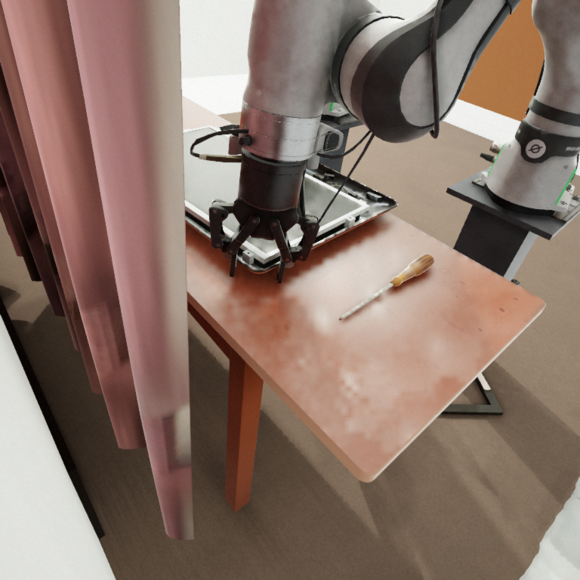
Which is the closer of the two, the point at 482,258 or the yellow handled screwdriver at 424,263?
the yellow handled screwdriver at 424,263

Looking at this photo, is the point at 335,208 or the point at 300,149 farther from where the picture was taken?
the point at 335,208

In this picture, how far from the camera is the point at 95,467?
about 843 mm

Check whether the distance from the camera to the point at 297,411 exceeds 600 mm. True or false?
false

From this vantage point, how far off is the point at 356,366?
about 501 mm

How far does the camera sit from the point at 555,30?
about 709 mm

